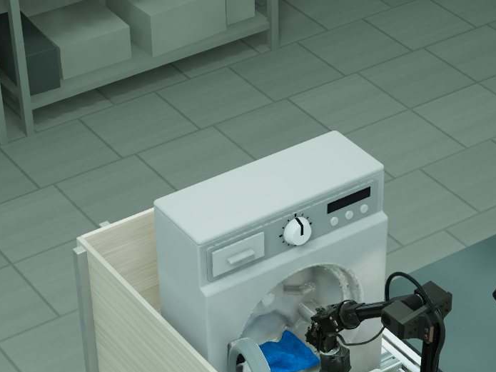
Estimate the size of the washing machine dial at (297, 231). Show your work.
True size ≈ 4.8 cm
Edge pixels: (297, 217), (297, 245)
Size in pixels = 245 - 217 = 28 px
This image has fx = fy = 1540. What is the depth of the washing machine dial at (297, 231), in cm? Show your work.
Distance = focal length × true size / size in pixels = 1540 × 4.8 / 28 = 264.0 cm
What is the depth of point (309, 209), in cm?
255.5
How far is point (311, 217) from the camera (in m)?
2.568
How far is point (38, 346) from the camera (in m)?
4.326
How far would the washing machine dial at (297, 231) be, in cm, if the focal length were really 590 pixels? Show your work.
Distance = focal length × true size / size in pixels = 590 × 4.8 / 28 = 101.1 cm
